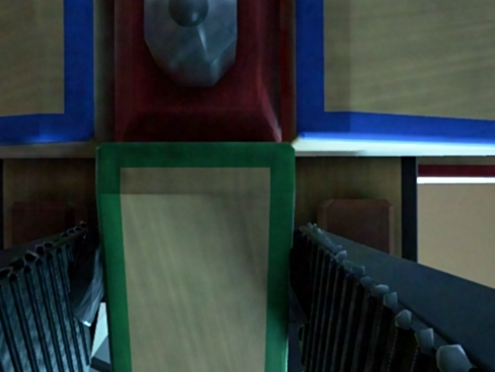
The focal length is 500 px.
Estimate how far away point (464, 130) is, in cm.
8.6
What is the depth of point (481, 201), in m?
0.792
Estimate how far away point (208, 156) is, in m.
0.078
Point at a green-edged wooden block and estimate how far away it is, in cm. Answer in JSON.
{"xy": [179, 218], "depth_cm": 8.0}
